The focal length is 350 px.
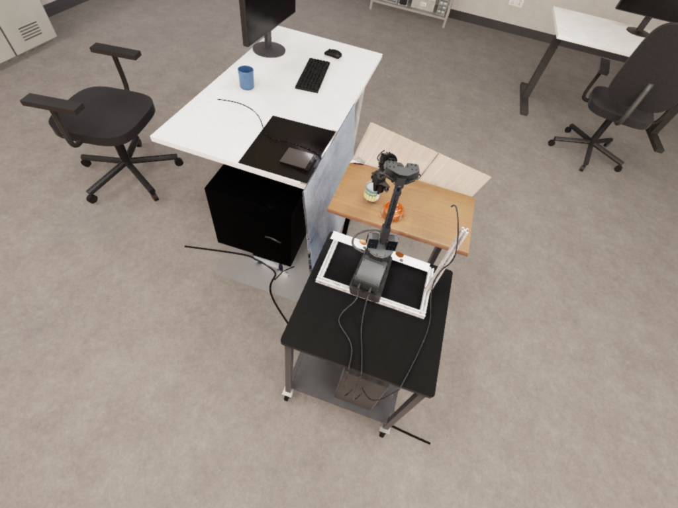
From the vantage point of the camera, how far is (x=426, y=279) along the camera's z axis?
1329mm

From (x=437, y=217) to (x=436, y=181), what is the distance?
207 millimetres

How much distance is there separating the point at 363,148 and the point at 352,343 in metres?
0.89

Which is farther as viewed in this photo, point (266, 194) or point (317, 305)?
point (266, 194)

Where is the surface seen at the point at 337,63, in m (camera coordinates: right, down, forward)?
(-0.010, -1.187, 2.190)

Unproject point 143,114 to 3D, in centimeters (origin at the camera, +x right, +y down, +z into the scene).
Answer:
(-113.9, -81.5, 205.3)

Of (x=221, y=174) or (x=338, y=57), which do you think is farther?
(x=338, y=57)

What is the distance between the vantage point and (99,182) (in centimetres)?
220.0

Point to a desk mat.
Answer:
(266, 148)

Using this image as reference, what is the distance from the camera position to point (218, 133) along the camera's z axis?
1643mm

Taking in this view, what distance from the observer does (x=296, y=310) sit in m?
1.21

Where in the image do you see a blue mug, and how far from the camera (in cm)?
(245, 76), 182.4 cm

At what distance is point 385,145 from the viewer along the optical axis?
1545 mm

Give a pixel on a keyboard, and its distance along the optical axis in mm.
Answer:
(305, 83), 1981 mm

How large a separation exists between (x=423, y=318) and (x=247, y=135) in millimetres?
1152

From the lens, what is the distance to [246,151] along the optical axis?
1589 millimetres

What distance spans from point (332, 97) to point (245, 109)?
1.586 feet

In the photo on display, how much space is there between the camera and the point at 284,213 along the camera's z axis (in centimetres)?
176.5

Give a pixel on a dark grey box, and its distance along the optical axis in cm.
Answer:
(290, 157), 157.4 cm

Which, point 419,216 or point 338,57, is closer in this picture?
point 419,216

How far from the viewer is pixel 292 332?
45.62 inches
